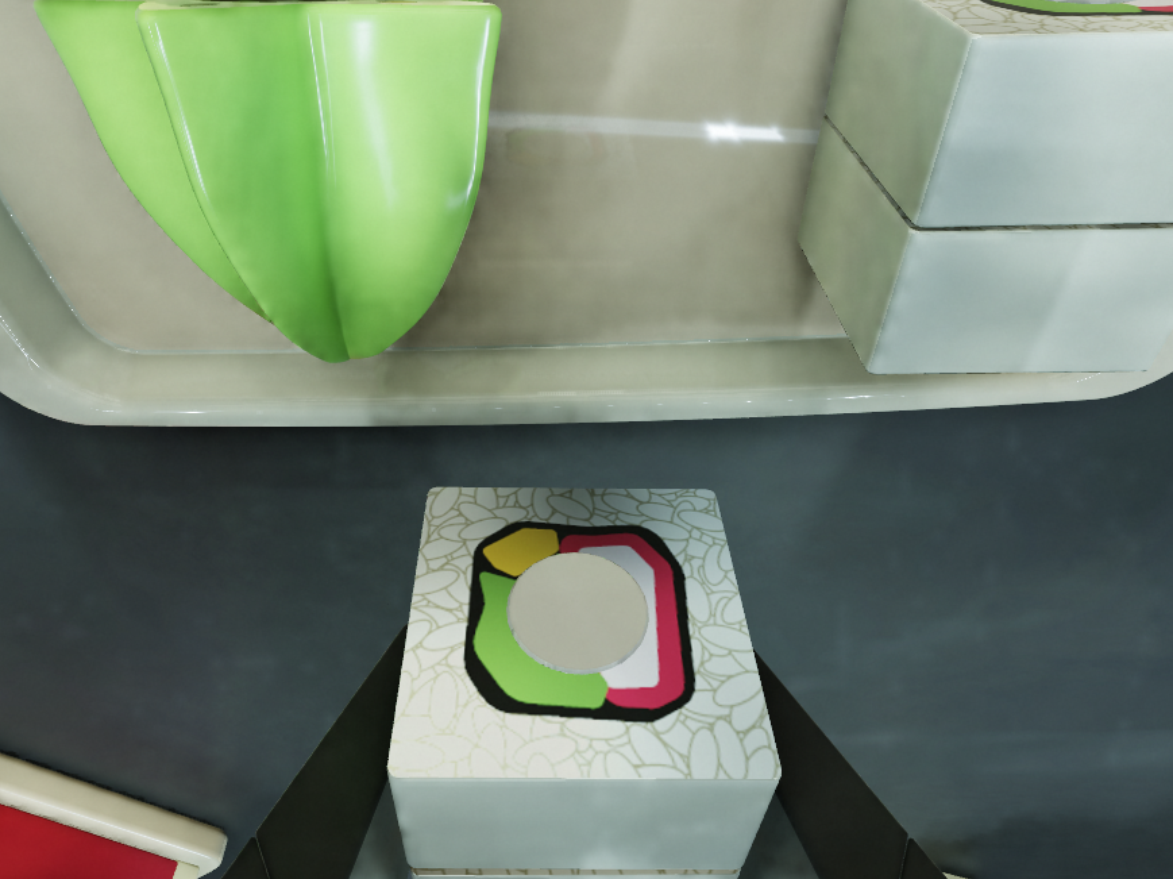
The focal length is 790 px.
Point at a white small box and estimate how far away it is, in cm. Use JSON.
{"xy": [573, 616], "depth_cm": 8.8}
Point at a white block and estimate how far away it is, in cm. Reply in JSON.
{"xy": [1072, 138], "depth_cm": 8.5}
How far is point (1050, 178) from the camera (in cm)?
8.8
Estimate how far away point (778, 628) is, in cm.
21.0
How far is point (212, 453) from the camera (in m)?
0.170
